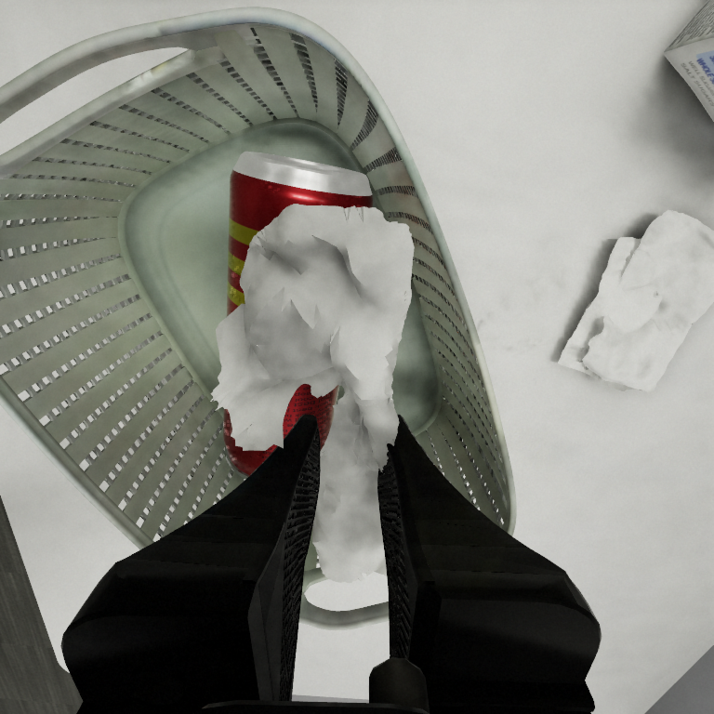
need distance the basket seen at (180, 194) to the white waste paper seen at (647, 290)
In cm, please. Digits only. 23.4
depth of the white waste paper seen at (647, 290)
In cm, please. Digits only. 20.2
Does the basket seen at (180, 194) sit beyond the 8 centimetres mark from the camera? Yes
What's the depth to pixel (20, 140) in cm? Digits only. 18.3
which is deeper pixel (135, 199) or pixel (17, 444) pixel (17, 444)
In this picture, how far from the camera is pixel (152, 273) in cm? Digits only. 20.8
